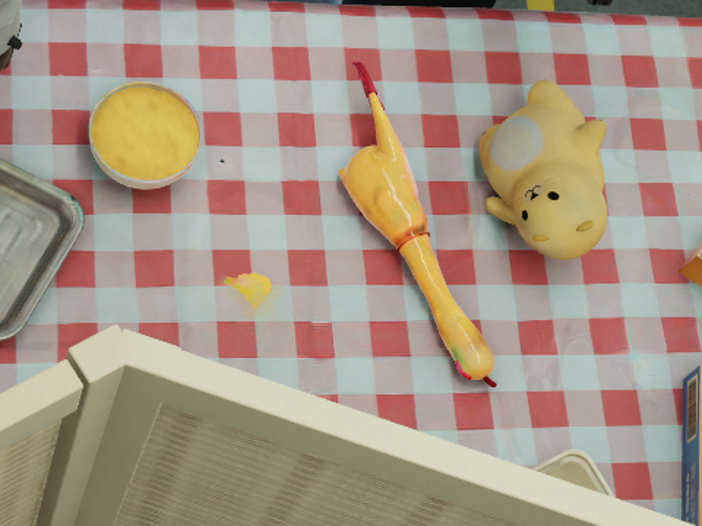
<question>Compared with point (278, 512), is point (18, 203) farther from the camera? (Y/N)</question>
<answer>Y</answer>
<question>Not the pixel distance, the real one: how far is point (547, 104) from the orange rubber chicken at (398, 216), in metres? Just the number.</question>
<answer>0.20</answer>
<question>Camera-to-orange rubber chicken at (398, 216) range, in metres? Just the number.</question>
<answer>1.85</answer>
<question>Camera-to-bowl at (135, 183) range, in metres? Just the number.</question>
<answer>1.81</answer>
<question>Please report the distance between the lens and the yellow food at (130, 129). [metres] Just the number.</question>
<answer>1.83</answer>
